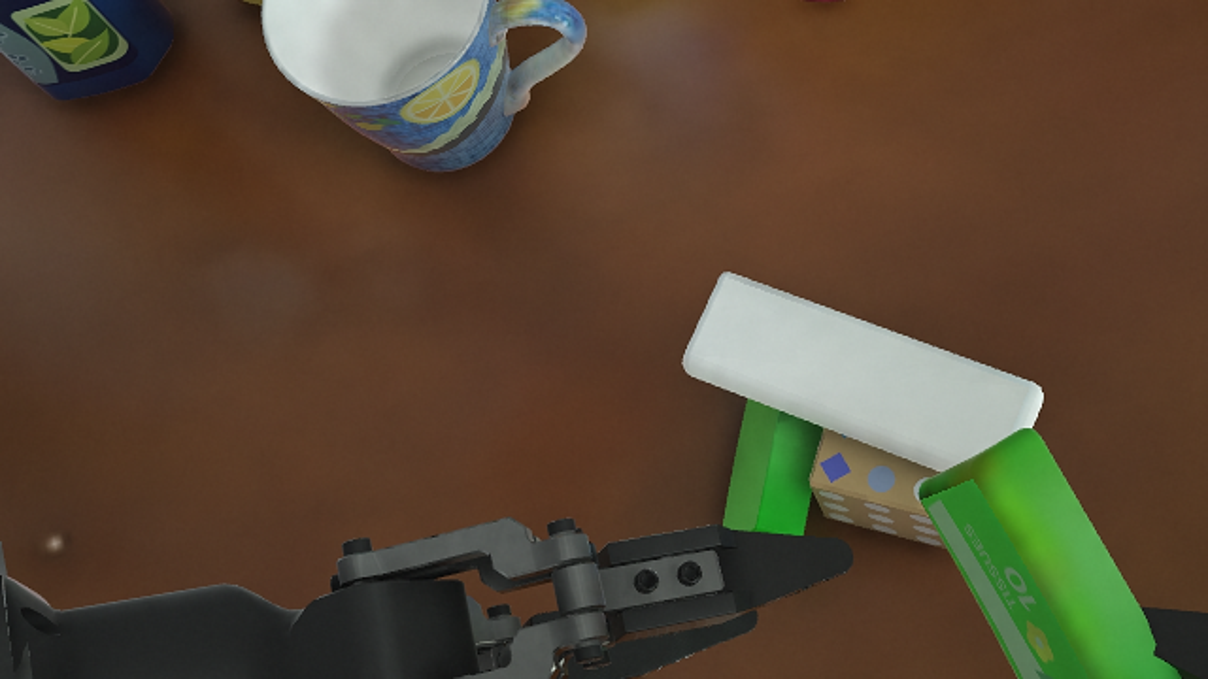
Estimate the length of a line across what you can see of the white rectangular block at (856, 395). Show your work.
True size ≈ 4.2 cm
Edge pixels: (843, 433), (881, 328)
Apparent size = sqrt((881 - 843)^2 + (433 - 328)^2) = 112 px
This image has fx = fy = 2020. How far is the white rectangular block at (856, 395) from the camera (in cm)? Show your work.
Depth = focal length * true size / apparent size = 2020 * 4.2 / 112 = 75.8 cm
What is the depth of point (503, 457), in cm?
83.9
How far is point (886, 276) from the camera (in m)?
0.828
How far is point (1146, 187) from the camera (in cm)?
81.7
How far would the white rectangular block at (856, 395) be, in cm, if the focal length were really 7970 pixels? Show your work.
Depth = focal length * true size / apparent size = 7970 * 4.2 / 112 = 298.9 cm
